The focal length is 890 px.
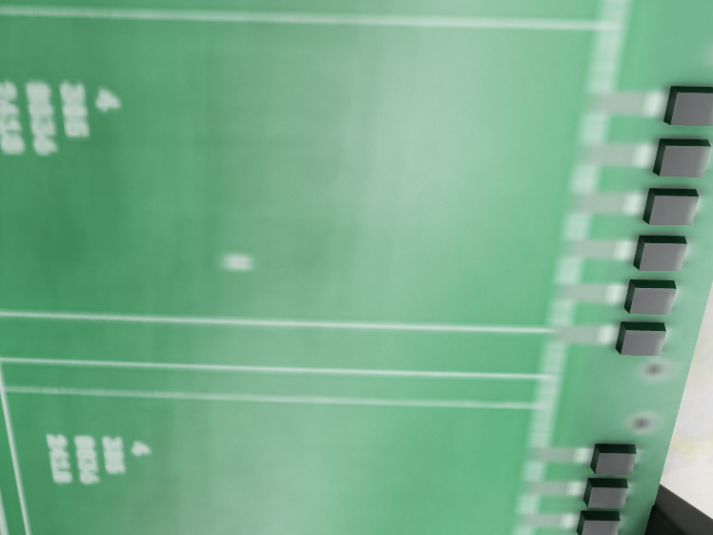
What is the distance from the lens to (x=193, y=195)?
8.1cm

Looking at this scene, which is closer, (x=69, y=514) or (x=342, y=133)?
(x=342, y=133)

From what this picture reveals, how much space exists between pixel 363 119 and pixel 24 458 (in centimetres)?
5.3

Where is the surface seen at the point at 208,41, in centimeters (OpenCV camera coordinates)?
(-1.2, -1.9, 7.5)

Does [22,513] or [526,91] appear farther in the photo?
[22,513]

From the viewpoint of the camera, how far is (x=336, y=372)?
9.1cm

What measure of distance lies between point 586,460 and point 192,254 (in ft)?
0.16

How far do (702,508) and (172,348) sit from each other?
8.4 cm

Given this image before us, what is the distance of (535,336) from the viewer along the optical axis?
0.09 meters

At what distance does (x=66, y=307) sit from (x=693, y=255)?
6.1 centimetres

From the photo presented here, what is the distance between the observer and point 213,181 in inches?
3.18

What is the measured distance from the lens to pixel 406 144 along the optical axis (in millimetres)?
79

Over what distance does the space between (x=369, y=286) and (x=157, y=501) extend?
3.6 centimetres

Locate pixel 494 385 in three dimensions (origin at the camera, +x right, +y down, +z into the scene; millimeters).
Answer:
(14, 12, 92)

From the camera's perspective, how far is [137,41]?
0.245ft

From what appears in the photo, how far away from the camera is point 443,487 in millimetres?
98

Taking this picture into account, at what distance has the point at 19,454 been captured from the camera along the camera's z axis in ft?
0.31

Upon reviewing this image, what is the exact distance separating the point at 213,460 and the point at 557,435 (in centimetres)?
3.7

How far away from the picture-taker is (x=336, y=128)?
0.258 ft

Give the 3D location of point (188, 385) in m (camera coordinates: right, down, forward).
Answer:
(-0.017, 0.012, 0.091)
